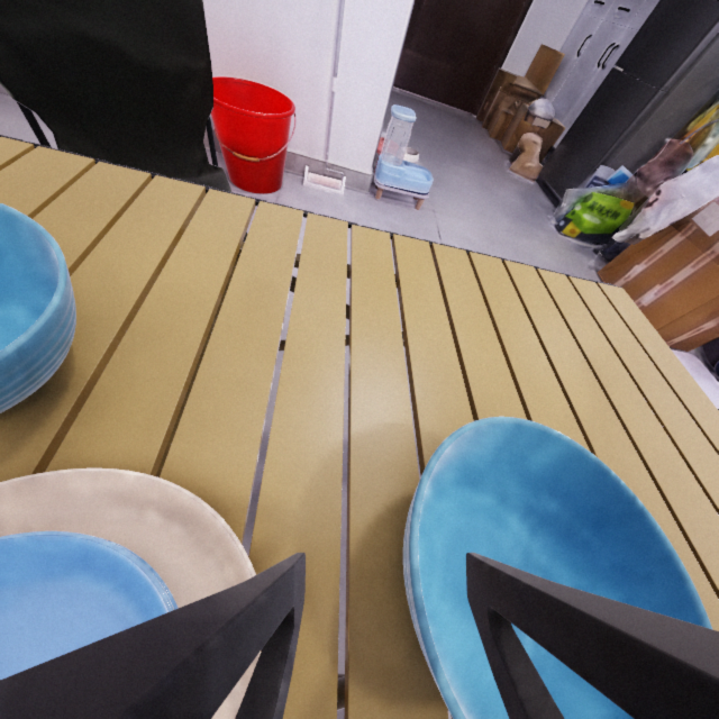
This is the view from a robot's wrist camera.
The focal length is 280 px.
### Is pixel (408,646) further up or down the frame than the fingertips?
Down.

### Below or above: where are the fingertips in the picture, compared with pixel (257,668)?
Above.

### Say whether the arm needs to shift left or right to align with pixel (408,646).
right

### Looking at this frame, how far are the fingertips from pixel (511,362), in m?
0.249

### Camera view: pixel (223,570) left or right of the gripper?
left

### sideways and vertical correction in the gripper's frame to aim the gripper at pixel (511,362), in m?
0.146 right / 0.080 up

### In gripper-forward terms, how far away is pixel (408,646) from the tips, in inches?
2.4

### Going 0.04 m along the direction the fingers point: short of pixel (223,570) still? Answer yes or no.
Yes.

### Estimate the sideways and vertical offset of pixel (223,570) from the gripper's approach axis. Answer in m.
0.077 left / 0.034 down

